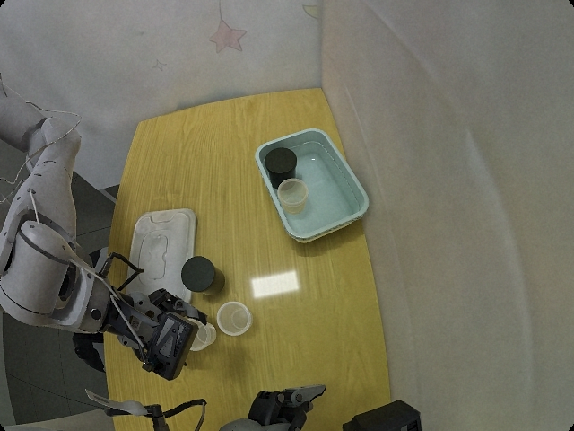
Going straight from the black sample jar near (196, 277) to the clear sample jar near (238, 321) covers 10.1 cm.
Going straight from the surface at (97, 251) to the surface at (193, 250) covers 86.7 cm.
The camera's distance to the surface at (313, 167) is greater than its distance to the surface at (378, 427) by 45.9 cm.
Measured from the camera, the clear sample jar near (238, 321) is 36.3 cm away.
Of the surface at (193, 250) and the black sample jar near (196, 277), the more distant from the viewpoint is the surface at (193, 250).
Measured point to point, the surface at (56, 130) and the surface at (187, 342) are 43.5 cm apart.
